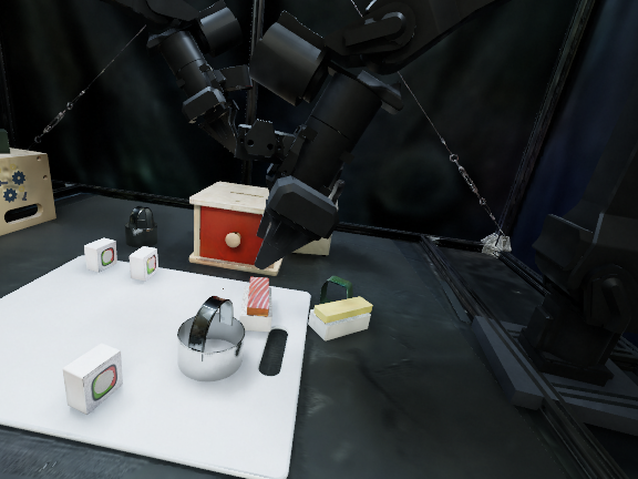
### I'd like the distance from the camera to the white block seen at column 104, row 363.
About 24.9 centimeters.

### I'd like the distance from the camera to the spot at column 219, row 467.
About 23.0 centimeters.

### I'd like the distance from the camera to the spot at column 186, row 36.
About 50.3 centimeters.

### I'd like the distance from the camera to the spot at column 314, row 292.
About 50.5 centimeters.

